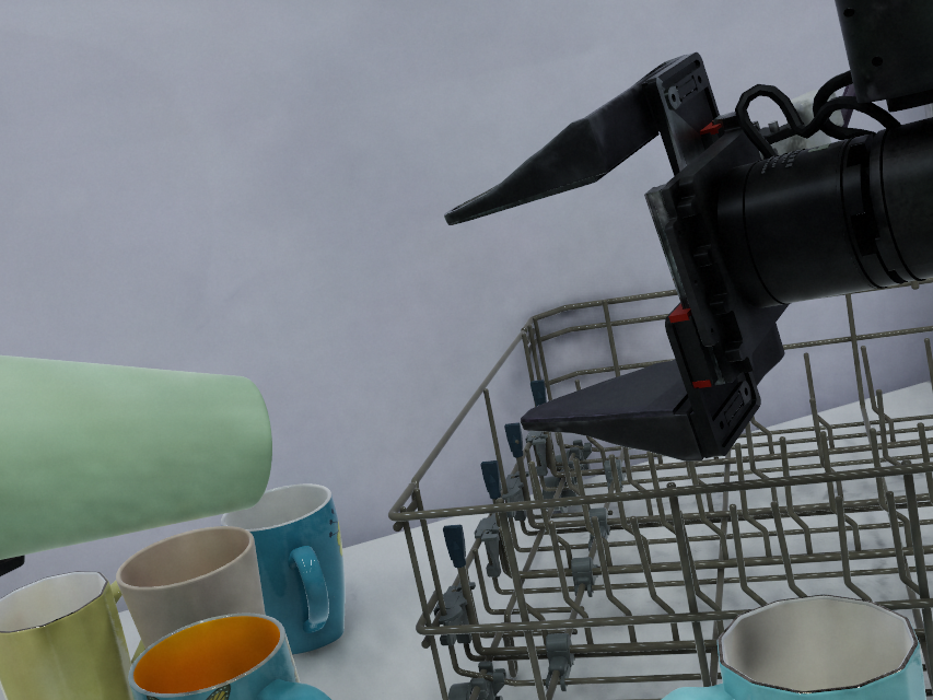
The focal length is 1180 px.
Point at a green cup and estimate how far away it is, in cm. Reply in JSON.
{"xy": [25, 456], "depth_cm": 45.5}
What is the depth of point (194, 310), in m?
0.98
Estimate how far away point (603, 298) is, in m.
1.05
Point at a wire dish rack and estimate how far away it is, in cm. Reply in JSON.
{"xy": [575, 466], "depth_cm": 77.2}
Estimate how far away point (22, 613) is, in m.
0.79
